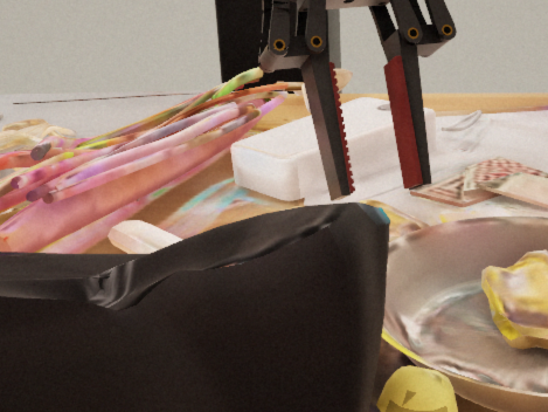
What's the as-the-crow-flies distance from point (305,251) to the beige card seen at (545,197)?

Around 29.3 centimeters

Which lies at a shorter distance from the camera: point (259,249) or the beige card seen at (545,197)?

Point (259,249)

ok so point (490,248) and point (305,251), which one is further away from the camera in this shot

Point (490,248)

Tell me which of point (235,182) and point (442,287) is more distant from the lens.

Point (235,182)

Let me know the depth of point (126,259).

Around 31.8 centimeters

